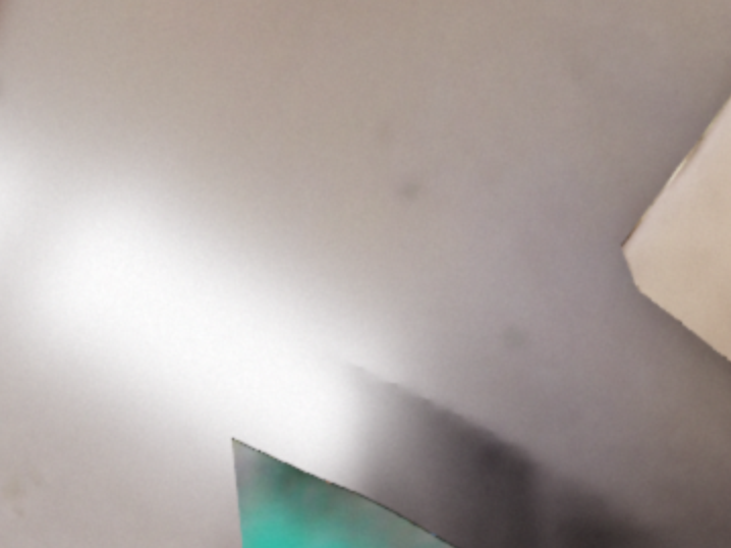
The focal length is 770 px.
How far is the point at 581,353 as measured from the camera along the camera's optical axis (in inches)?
6.23

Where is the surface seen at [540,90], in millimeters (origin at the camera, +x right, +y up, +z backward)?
(36, 39, -155)

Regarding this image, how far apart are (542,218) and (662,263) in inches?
1.08

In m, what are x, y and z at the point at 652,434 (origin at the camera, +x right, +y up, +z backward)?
(0.064, -0.034, -0.159)

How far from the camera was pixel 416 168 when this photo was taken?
156 mm

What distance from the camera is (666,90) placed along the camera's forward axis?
0.154 meters

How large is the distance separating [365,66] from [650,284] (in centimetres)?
7.4

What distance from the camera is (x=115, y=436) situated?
16.1 centimetres

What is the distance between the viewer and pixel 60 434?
0.162 metres

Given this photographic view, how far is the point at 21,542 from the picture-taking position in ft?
0.538

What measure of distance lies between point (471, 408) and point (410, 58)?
0.074m

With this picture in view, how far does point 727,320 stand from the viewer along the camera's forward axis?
155 millimetres

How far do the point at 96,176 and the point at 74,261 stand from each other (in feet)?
0.062

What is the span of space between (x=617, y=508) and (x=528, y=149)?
0.081m

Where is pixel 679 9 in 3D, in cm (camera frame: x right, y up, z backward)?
(6.7, 5.9, -15.3)

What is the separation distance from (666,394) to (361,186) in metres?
0.080

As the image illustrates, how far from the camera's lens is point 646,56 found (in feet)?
0.504

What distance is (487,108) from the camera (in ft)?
0.509
